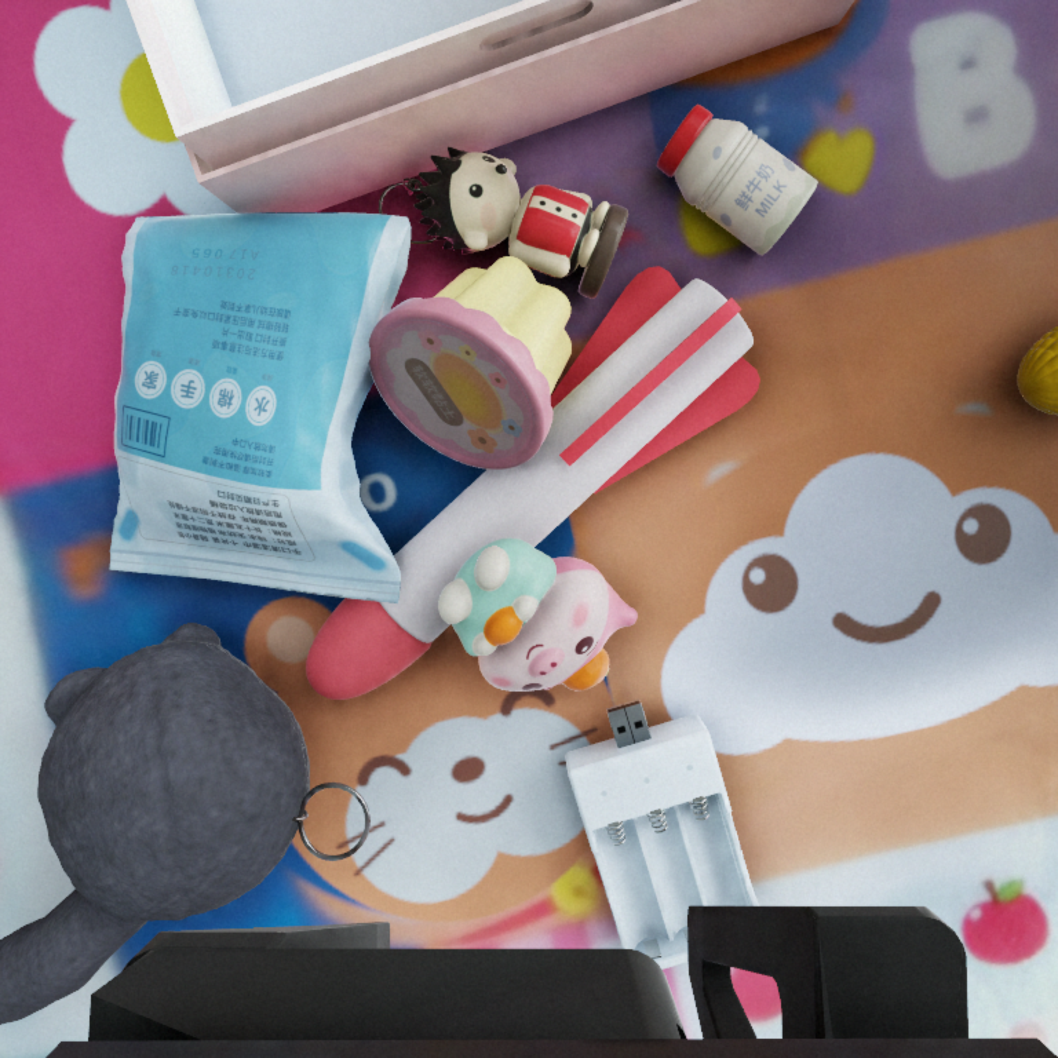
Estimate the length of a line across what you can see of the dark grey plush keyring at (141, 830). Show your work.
Physical size ≈ 8.1 cm
Opposite edges: (65, 676), (185, 917)
Apparent size = sqrt((185 - 65)^2 + (917 - 676)^2) = 269 px
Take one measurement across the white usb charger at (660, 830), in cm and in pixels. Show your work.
Physical size ≈ 4.7 cm
Opposite edges: (592, 852), (731, 808)
Apparent size = sqrt((731 - 592)^2 + (852 - 808)^2) = 146 px
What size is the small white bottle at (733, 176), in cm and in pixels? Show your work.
Physical size ≈ 4.4 cm
Opposite edges: (675, 133), (793, 221)
Apparent size = sqrt((793 - 675)^2 + (221 - 133)^2) = 147 px
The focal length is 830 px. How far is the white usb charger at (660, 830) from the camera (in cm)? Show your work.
Distance = focal length * physical size / apparent size = 830 * 4.7 / 146 = 26.7 cm
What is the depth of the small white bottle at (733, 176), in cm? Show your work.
Distance = focal length * physical size / apparent size = 830 * 4.4 / 147 = 24.8 cm
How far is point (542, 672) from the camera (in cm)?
24.7
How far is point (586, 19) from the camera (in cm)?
21.7
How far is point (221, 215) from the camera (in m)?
0.250
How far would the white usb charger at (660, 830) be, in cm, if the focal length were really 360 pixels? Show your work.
Distance = focal length * physical size / apparent size = 360 * 4.7 / 146 = 11.6 cm
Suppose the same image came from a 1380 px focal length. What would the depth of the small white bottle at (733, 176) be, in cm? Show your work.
Distance = focal length * physical size / apparent size = 1380 * 4.4 / 147 = 41.3 cm
